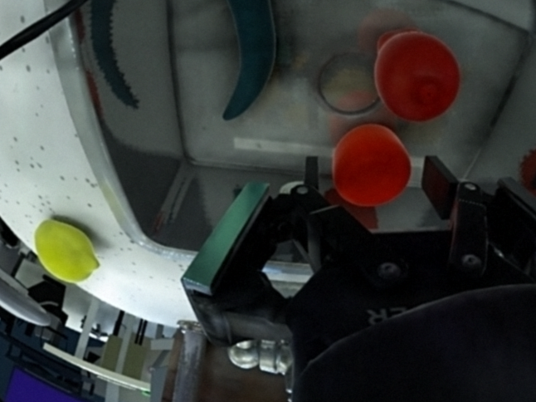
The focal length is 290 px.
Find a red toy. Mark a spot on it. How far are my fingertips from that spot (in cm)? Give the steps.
Where the fingertips would meet: at (371, 163), depth ≈ 17.1 cm
Red toy: at (358, 154), depth ≈ 15.2 cm
Forward = object depth - fingertip depth = 15.2 - 17.1 = -1.9 cm
Right of the fingertips ≈ -1.1 cm
Down from the fingertips ≈ -0.4 cm
Straight-line distance = √(forward² + right² + down²) = √((-1.9)² + (-1.1)² + (-0.4)²) = 2.2 cm
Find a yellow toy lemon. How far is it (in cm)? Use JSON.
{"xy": [75, 260], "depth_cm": 13.0}
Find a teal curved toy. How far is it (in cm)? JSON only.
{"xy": [247, 22], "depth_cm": 11.8}
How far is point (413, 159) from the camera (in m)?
0.195
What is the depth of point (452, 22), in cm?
12.9
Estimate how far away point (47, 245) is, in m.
0.125
